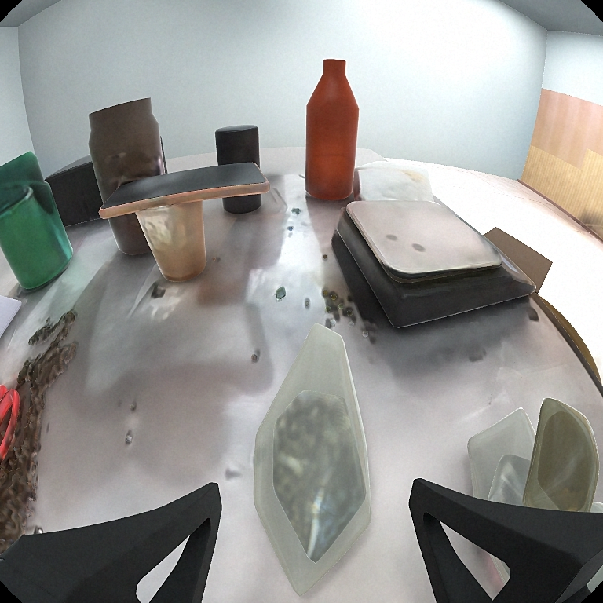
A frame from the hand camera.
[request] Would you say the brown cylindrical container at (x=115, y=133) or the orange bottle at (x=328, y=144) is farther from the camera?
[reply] the orange bottle
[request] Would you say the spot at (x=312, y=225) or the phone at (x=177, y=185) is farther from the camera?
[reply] the spot at (x=312, y=225)
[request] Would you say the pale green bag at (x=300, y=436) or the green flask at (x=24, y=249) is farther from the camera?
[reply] the green flask
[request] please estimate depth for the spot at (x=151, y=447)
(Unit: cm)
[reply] 15.0 centimeters
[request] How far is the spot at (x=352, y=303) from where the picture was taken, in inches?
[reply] 10.1 inches
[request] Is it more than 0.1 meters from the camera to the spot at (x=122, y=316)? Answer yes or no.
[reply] yes
